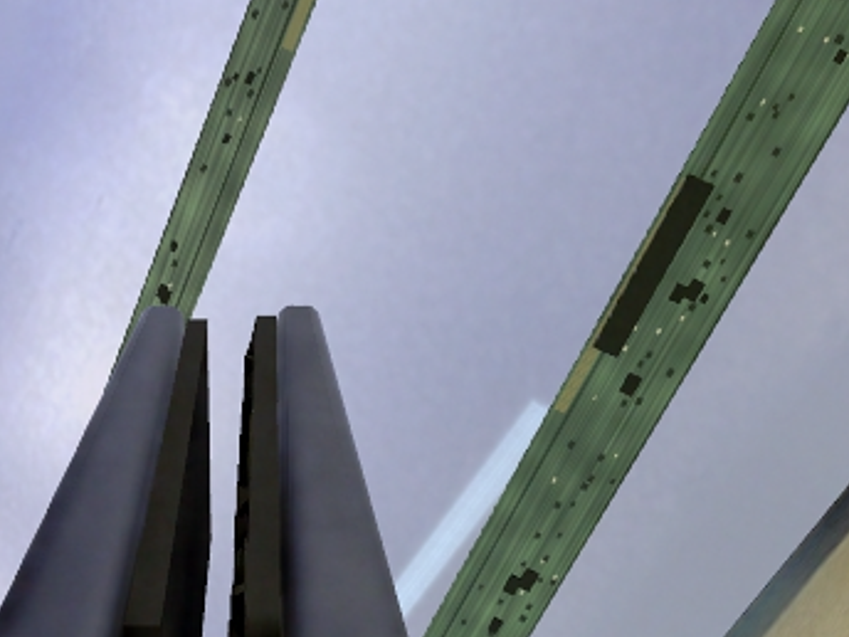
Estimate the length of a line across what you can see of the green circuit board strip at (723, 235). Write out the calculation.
Actual size ≈ 2.0 cm
Opposite edges: (664, 200), (757, 255)
Apparent size = √((757 - 664)² + (255 - 200)²) = 108 px
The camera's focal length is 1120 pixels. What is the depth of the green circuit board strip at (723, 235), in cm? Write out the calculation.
Distance from the camera = focal length · actual size / apparent size = 1120 · 2.0 / 108 = 20.7 cm
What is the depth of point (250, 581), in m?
0.065
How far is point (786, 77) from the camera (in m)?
0.197
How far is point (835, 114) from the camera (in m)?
0.197
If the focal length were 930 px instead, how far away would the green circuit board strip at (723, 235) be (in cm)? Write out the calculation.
Distance from the camera = focal length · actual size / apparent size = 930 · 2.0 / 108 = 17.2 cm
